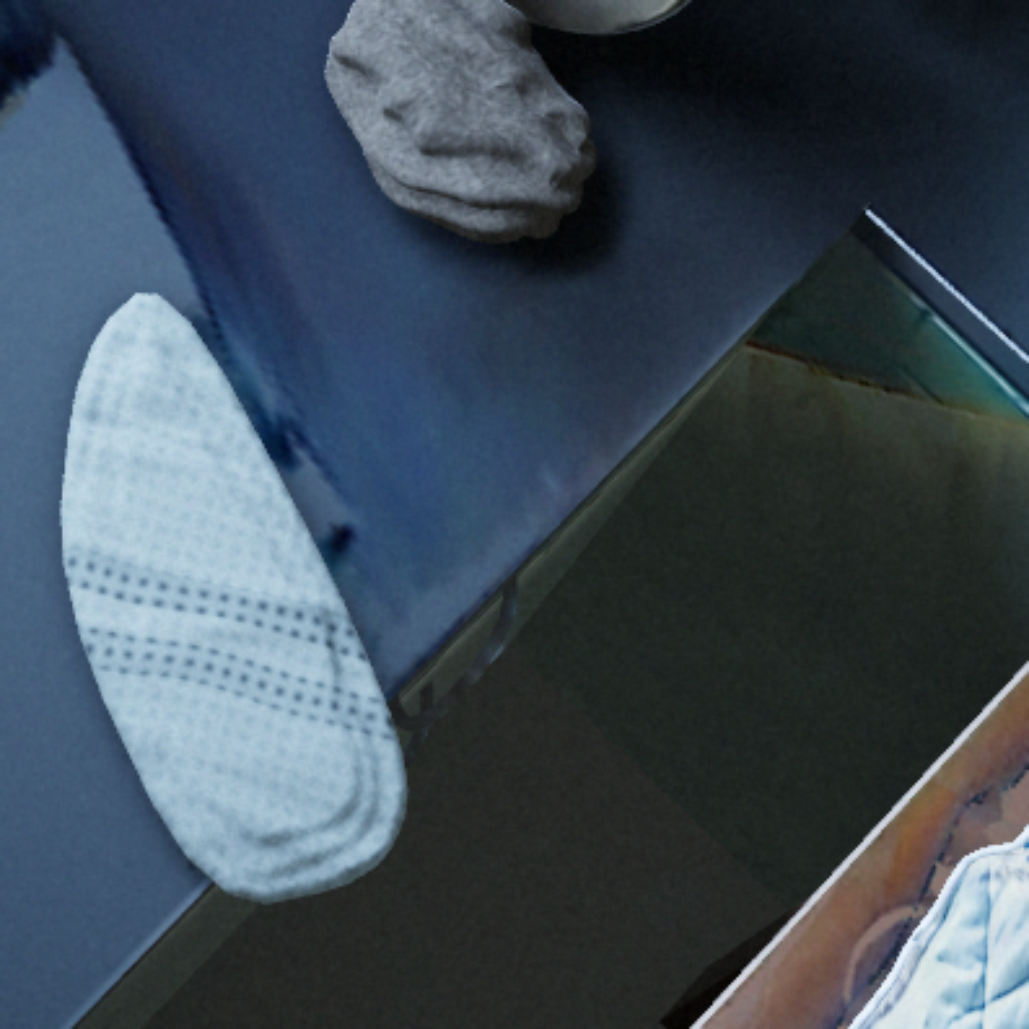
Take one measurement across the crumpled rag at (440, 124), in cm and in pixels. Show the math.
Real span ≈ 9.0 cm
Endpoints: (368, 163), (546, 68)
Span in pixels = √((546 − 368)² + (163 − 68)²) = 202 px
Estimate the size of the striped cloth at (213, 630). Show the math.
Real span ≈ 24.8 cm
Endpoints: (85, 360), (335, 888)
Span in pixels = √((335 − 85)² + (888 − 360)²) = 584 px
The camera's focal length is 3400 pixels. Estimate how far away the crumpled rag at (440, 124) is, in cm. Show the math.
Depth = focal length × real span ÷ span in pixels = 3400 × 9.0 ÷ 202 = 151.5 cm
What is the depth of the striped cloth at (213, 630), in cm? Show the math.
Depth = focal length × real span ÷ span in pixels = 3400 × 24.8 ÷ 584 = 144.4 cm
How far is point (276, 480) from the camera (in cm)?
144.2
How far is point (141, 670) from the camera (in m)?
1.401
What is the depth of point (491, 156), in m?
1.473
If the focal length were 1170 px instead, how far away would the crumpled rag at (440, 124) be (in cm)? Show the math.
Depth = focal length × real span ÷ span in pixels = 1170 × 9.0 ÷ 202 = 52.1 cm
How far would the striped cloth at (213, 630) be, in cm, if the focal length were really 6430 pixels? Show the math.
Depth = focal length × real span ÷ span in pixels = 6430 × 24.8 ÷ 584 = 273.1 cm
